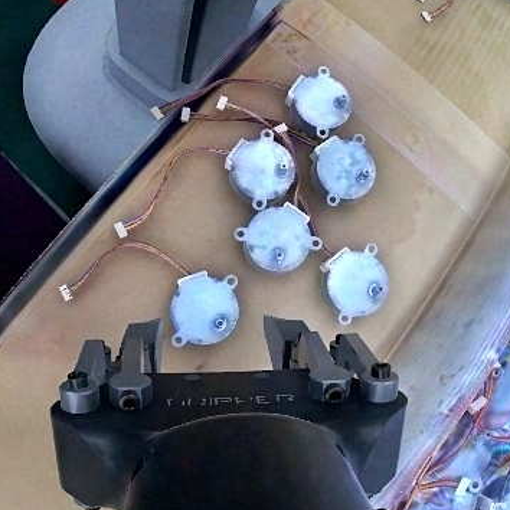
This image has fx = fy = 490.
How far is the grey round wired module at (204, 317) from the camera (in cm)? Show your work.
Physical span ≈ 4.0 cm
Edge pixels: (202, 271), (206, 344)
Span in the image = √((206 − 202)² + (344 − 271)²) = 73 px
Distance = focal length × physical span / span in the image = 490 × 4.0 / 73 = 26.8 cm
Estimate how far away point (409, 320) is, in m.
0.278
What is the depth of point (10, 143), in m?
1.099
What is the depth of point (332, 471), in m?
0.072
